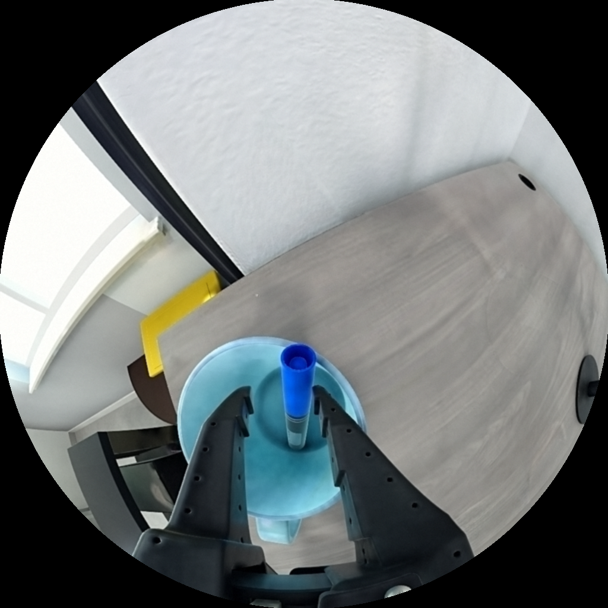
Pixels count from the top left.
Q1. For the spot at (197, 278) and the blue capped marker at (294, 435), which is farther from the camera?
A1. the spot at (197, 278)

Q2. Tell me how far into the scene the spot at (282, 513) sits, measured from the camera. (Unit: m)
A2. 0.063 meters

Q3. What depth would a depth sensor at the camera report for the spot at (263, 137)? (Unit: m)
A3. 0.131 meters

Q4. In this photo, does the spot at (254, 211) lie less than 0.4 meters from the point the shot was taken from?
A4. yes

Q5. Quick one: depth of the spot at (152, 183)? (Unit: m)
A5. 0.208 meters

